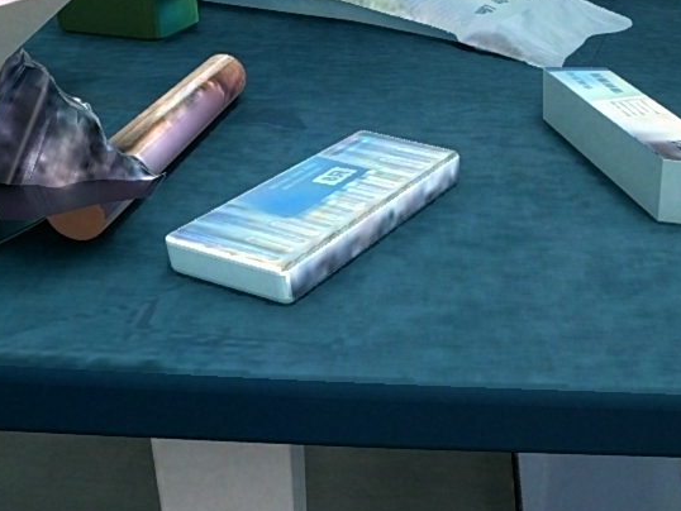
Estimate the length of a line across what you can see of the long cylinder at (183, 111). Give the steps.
True size ~ 2.3 cm
Endpoints: (166, 94), (202, 130)
Apparent size = sqrt((202 - 166)**2 + (130 - 94)**2) = 51 px
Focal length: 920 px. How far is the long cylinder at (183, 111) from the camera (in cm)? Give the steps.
Depth = focal length * true size / apparent size = 920 * 2.3 / 51 = 41.5 cm
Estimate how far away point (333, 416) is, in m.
0.292
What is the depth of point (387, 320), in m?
0.319
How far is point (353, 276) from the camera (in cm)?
34.6
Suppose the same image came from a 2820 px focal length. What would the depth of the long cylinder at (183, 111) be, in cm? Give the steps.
Depth = focal length * true size / apparent size = 2820 * 2.3 / 51 = 127.2 cm
